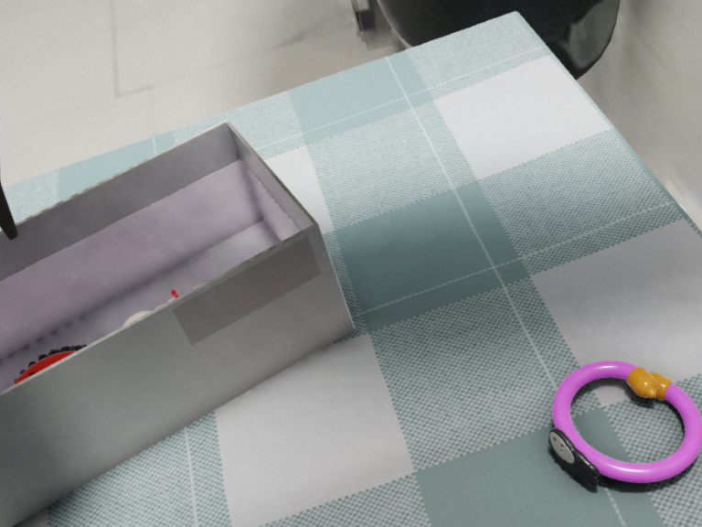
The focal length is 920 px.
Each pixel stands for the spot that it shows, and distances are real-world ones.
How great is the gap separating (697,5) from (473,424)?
41.2 cm

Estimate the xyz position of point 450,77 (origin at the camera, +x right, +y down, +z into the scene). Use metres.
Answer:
(0.058, -0.109, 0.535)

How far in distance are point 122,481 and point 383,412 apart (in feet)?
0.364

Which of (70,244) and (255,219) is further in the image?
(255,219)

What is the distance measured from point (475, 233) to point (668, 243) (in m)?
0.089

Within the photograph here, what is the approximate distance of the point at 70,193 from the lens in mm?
541

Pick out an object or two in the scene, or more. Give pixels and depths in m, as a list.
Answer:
- purple bangle (580, 461): 0.322 m

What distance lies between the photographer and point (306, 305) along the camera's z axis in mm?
388

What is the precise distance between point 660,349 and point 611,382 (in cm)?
2.6

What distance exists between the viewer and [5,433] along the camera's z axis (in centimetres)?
35.0

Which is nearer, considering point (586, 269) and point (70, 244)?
point (586, 269)

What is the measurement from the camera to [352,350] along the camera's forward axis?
403 millimetres

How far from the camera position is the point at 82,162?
0.562m

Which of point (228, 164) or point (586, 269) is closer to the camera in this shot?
point (586, 269)

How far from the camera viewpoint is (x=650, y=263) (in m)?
0.398

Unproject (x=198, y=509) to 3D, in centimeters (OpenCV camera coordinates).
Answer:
(-6.0, 9.7, 36.3)

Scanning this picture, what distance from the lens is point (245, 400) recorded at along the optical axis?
1.303 feet

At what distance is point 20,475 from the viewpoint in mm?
365
